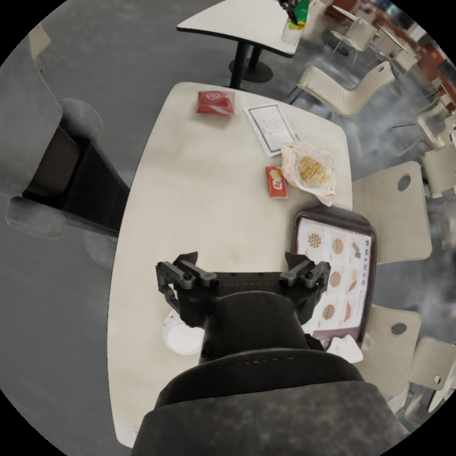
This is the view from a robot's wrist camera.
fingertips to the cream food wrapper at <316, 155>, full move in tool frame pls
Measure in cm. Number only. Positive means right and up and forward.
[+19.5, +16.4, +22.0]
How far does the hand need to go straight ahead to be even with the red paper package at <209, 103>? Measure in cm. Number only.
25.9
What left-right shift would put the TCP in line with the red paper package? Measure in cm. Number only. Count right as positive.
-6.9
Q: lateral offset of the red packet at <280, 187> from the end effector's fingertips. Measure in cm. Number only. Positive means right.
+10.4
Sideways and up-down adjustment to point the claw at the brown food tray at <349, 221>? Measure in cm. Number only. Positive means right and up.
[+29.8, +0.3]
